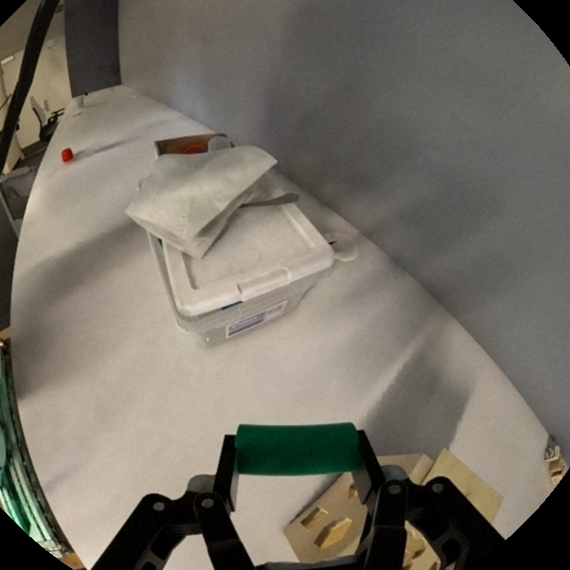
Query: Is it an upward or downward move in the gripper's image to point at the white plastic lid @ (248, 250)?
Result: up
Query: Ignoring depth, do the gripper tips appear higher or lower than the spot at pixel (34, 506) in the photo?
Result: higher
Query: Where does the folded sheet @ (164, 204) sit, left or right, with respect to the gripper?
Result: left
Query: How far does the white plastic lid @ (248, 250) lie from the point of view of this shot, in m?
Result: 0.313
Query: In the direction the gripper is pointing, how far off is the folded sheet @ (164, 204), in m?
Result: 0.196
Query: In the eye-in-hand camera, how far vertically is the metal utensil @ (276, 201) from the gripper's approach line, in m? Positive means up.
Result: 0.155
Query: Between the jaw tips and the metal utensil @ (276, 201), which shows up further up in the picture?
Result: the metal utensil @ (276, 201)
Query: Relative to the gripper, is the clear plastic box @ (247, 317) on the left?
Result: yes
